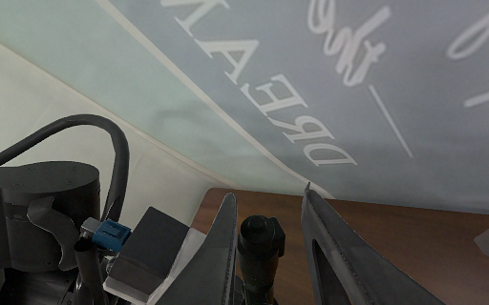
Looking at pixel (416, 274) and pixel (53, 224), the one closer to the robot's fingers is pixel (53, 224).
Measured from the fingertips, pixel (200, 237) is 5.1 centimeters away.
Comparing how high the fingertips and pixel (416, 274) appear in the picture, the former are higher.
